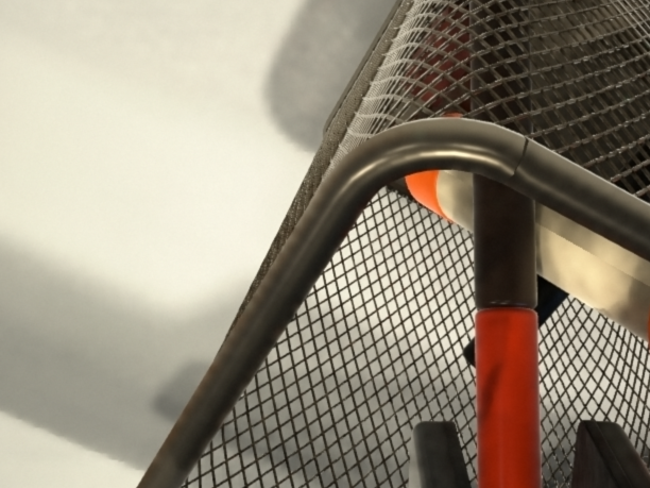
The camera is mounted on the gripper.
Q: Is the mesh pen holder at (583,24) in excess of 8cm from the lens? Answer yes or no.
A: Yes
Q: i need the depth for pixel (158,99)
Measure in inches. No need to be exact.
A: Roughly 9in
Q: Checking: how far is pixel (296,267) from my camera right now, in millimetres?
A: Roughly 114mm
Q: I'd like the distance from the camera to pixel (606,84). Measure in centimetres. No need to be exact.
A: Roughly 21cm
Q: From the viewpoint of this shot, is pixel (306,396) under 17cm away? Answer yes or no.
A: No
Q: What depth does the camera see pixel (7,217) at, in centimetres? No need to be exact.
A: Roughly 26cm
